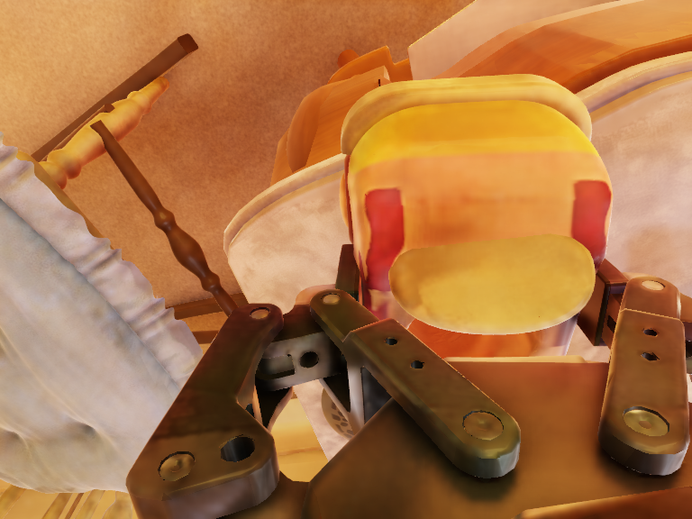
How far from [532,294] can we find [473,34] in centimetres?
46.0

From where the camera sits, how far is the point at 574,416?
0.081 meters

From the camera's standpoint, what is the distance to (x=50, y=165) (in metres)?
0.485

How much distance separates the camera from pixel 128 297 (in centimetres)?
41.7

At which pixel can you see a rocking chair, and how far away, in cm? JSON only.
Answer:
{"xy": [125, 112], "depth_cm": 59.4}

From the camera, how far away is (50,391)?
451 mm

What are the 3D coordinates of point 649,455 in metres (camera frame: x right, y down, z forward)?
(0.044, 0.029, 0.067)

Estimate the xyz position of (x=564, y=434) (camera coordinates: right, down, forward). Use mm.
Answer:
(37, 30, 78)

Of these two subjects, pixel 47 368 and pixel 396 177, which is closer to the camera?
pixel 396 177

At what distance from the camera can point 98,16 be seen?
0.704m

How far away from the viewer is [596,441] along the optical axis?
76 millimetres

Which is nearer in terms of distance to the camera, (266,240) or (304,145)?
(266,240)

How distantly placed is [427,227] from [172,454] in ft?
0.264

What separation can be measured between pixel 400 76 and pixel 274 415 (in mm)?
580

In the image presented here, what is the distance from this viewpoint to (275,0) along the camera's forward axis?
68.1 cm

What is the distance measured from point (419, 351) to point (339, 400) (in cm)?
3.6

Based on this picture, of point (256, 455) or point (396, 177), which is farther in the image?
point (396, 177)

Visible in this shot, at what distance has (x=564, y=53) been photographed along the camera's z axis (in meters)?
0.261
